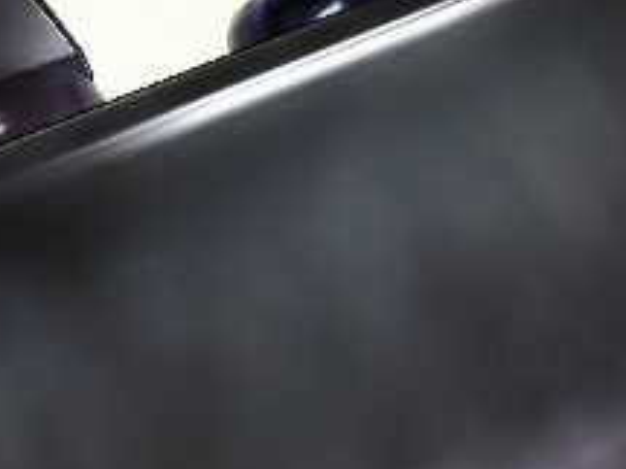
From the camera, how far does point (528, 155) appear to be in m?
0.161

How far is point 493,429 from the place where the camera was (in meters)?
0.153

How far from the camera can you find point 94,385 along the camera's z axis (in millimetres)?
142

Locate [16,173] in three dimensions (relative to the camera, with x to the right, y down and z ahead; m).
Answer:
(-0.029, -0.006, 0.144)

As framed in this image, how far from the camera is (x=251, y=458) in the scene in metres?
0.144

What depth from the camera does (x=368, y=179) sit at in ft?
0.508

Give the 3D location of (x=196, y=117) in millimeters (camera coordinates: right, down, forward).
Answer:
(-12, -12, 151)

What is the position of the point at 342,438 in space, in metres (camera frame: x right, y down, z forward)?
(0.003, 0.020, 0.148)

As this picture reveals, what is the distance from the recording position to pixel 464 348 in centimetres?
15.4

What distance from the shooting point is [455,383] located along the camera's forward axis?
152mm

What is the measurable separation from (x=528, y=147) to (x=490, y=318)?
0.063ft

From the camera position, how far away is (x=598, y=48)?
16.7cm

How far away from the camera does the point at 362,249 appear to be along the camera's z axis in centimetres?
15.3
